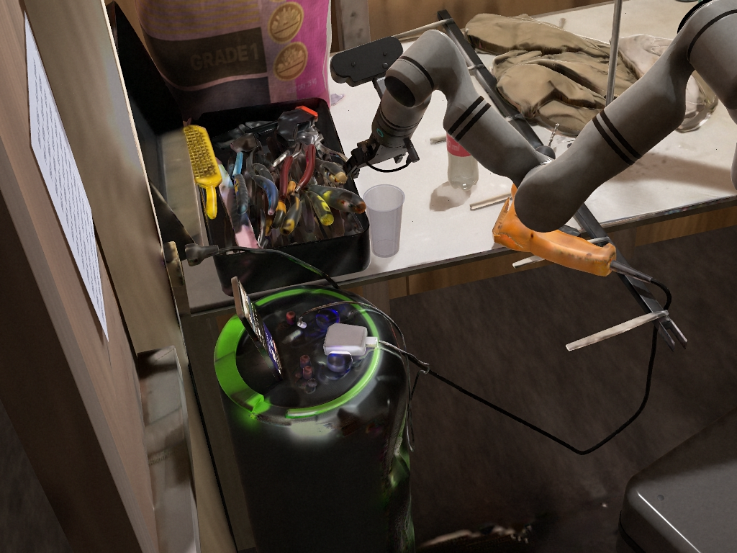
(1) What is the distance between the camera and pixel (x=292, y=500)?
[A] 3.02 m [B] 1.55 m
Solution: B
(2) How far is the long grey metal rod at (x=611, y=69) from where the picture was taken?
[A] 1.75 m [B] 3.04 m [C] 9.19 m [D] 5.28 m
Solution: A
(3) how far the phone at (x=260, y=330) from pixel (x=292, y=500)
[A] 0.26 m [B] 0.46 m
Solution: A
